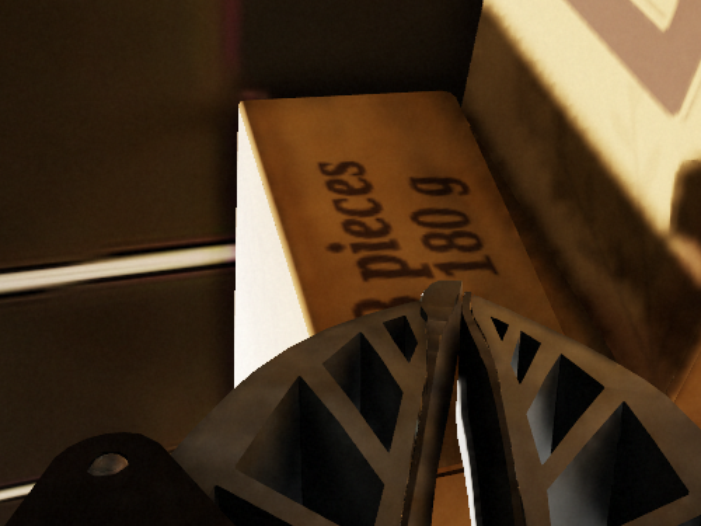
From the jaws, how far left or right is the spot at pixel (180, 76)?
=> 5.9 centimetres to the left
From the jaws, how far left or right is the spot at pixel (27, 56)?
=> 8.3 centimetres to the left
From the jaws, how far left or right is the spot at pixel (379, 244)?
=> 1.4 centimetres to the left
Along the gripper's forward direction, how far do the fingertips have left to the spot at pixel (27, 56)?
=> 5.7 centimetres
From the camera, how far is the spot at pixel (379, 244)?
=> 15.4 centimetres
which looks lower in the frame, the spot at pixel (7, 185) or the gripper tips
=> the gripper tips
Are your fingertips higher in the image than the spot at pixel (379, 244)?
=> no
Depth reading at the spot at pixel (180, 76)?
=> 17.9 centimetres
